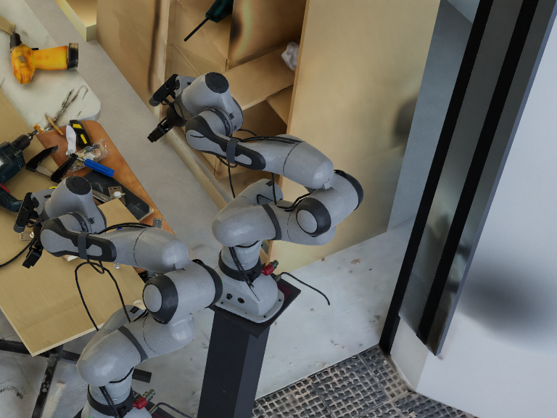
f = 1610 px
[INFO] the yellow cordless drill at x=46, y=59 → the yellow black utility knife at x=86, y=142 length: 0.40m
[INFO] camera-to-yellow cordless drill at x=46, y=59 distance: 5.37m
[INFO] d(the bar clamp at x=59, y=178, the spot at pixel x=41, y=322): 0.55m
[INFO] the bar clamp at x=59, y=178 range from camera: 5.00m
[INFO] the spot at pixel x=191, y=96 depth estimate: 4.43m
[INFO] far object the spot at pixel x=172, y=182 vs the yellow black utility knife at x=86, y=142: the spot at pixel x=172, y=182
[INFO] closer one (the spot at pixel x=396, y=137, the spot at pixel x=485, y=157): the spot at pixel x=485, y=157
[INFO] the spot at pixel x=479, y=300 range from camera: 5.21m
